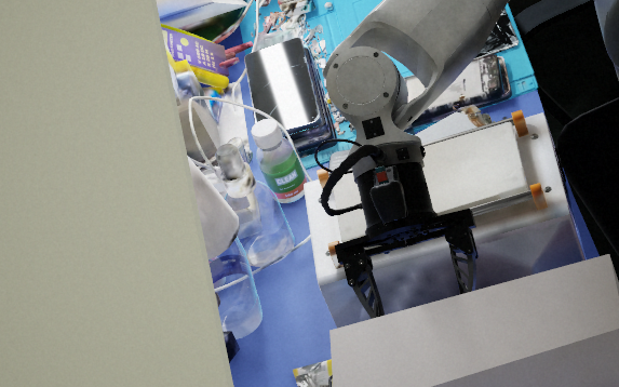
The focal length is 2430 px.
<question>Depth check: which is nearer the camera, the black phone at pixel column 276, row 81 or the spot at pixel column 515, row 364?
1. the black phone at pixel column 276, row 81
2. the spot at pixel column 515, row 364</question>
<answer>2. the spot at pixel column 515, row 364</answer>
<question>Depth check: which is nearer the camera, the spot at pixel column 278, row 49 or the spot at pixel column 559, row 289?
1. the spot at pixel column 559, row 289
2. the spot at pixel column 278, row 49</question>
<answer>1. the spot at pixel column 559, row 289</answer>
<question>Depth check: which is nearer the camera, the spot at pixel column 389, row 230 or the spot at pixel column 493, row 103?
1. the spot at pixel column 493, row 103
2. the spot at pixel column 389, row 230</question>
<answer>2. the spot at pixel column 389, row 230</answer>
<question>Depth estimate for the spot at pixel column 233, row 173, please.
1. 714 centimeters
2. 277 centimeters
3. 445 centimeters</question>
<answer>2. 277 centimeters</answer>
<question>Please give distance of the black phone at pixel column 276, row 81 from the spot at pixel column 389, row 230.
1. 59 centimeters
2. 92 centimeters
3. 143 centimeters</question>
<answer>1. 59 centimeters</answer>
